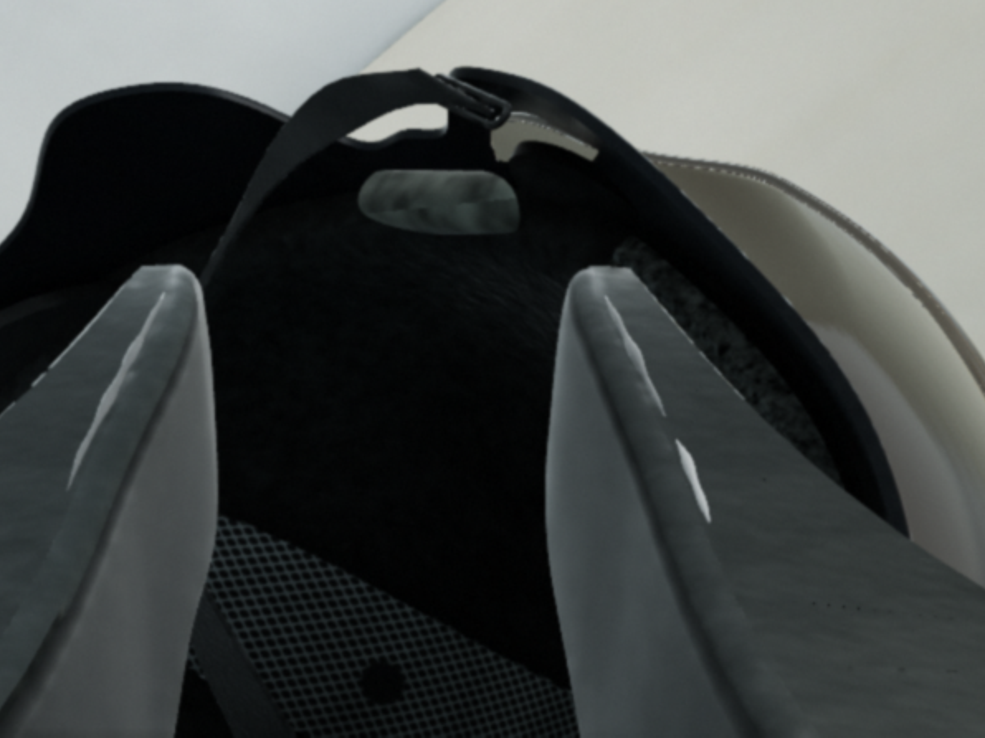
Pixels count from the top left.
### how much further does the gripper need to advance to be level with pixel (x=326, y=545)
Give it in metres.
About 0.206 m.

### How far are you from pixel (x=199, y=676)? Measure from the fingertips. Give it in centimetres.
About 29.4 cm.

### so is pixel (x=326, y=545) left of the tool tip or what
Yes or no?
Yes.

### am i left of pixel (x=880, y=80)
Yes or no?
Yes.

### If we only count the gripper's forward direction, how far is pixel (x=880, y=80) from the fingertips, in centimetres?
About 31.1 cm.

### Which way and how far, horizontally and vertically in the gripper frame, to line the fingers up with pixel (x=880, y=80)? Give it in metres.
0.141 m right, 0.113 m down.

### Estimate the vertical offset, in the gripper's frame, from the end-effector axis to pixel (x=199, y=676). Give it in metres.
0.225 m down.

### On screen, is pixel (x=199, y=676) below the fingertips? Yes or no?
Yes.

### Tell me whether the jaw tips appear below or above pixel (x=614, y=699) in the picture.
Above.

